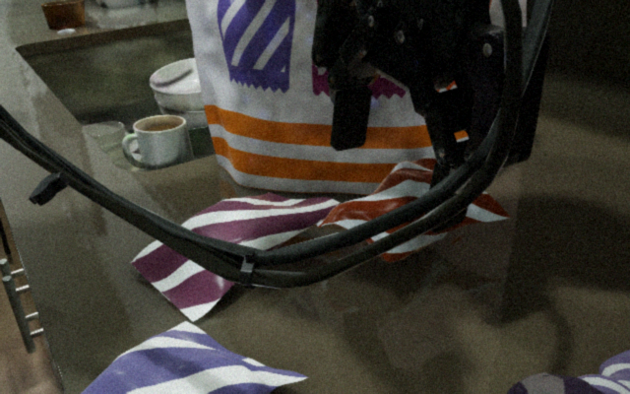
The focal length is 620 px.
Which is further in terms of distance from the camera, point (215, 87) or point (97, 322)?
point (215, 87)

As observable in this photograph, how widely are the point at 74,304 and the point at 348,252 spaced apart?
0.162 meters

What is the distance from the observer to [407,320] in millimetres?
314

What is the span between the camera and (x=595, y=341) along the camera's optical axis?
11.42 inches

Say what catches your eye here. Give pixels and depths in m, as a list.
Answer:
- mug (166, 135): 0.987 m

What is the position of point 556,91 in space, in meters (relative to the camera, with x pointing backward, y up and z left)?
(-0.636, 0.109, -0.250)

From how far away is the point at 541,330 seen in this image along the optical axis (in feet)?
0.983

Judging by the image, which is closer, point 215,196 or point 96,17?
point 215,196

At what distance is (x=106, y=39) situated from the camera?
3.767 feet

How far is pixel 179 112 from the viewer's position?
1069 millimetres

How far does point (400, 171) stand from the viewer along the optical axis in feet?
1.213

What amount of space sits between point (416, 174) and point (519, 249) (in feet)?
0.249

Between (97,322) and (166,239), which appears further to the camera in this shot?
(97,322)

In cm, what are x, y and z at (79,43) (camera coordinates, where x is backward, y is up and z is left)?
(-112.6, 28.0, 43.1)

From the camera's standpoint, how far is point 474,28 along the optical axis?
25.5 centimetres

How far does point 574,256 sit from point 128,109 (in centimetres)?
102.7

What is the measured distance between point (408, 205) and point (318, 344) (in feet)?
0.438

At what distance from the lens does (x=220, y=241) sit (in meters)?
0.206
